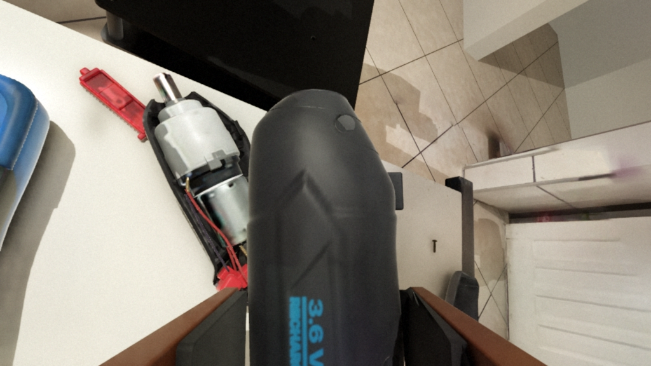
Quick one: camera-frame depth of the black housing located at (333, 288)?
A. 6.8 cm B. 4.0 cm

A

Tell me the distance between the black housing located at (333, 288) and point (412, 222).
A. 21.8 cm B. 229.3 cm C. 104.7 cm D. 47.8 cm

A

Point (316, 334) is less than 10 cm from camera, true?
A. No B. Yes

B

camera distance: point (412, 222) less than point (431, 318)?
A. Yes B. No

B

